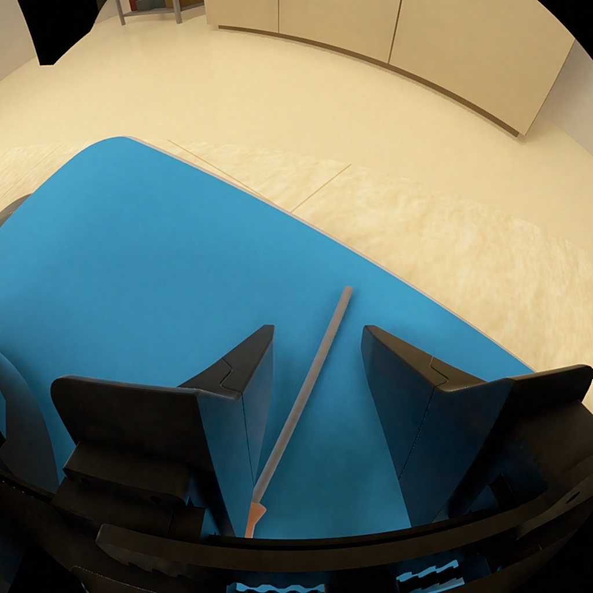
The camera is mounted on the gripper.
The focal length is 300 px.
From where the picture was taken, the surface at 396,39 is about 0.720 m away.
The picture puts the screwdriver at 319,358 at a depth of 0.124 m.
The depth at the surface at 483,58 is 0.586 m.
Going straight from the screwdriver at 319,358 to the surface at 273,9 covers 1.448 m.
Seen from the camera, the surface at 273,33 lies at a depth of 1.036 m.
